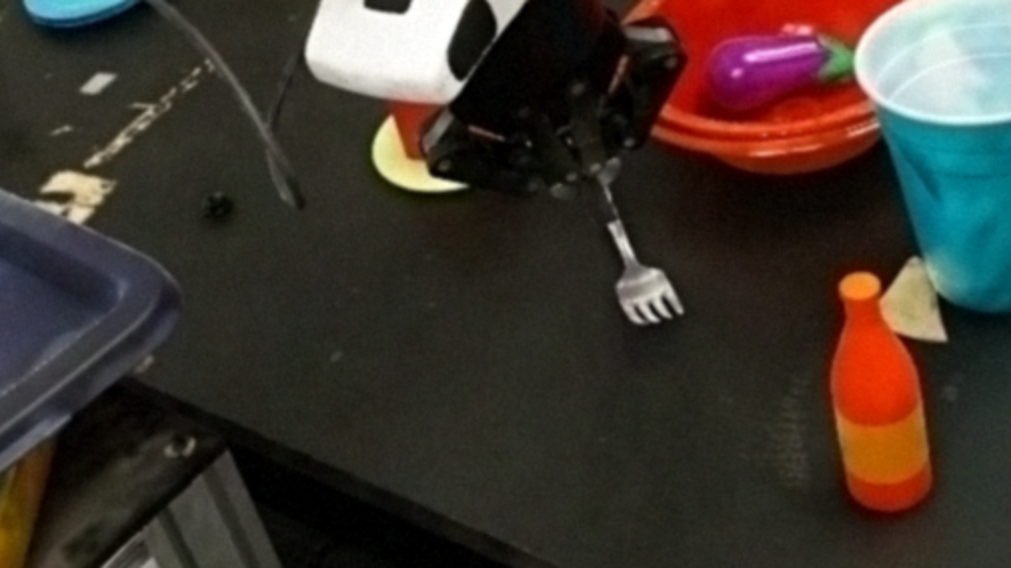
**Question:** Tell me how wide the orange bottle is. Answer in inches.
**Answer:** 1.3

